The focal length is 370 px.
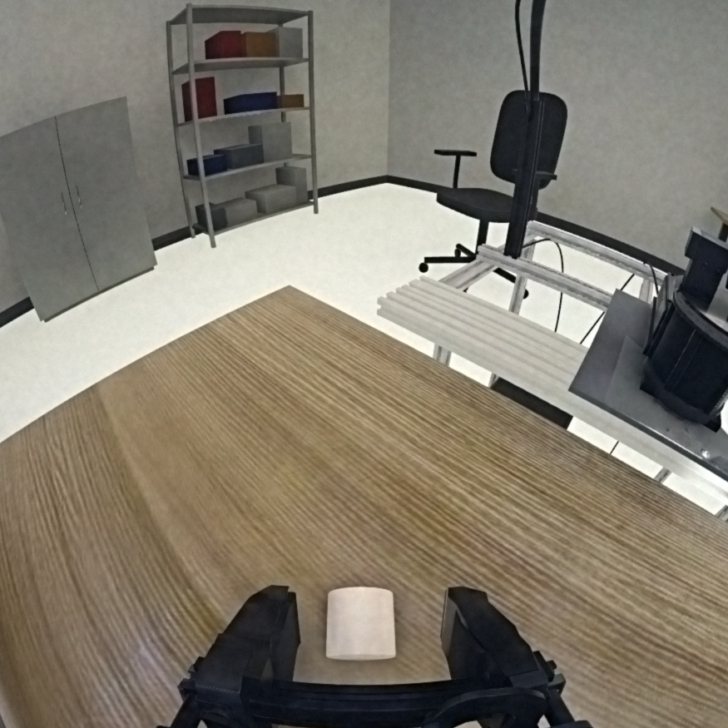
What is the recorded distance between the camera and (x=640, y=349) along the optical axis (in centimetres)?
29.0

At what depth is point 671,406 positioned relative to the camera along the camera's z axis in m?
0.221

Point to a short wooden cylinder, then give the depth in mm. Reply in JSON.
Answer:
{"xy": [351, 623], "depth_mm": 121}

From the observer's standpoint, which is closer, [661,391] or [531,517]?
[531,517]

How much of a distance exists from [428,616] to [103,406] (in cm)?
27.7

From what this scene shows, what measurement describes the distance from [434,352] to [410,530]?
0.362 m

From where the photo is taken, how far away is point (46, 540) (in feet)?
0.499

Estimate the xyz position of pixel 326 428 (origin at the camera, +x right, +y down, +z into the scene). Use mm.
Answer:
(-25, 42, 239)

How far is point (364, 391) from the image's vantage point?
26.7 cm

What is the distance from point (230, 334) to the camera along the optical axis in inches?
12.69

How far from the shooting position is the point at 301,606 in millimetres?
149

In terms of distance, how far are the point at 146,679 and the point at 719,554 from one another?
1.118ft

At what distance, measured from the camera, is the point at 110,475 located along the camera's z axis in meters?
0.198

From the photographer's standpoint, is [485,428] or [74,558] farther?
[485,428]

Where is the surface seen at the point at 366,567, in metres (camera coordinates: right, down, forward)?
(0.001, 0.103, 0.166)

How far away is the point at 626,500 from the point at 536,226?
1.822 feet

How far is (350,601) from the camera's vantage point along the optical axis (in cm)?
12.8
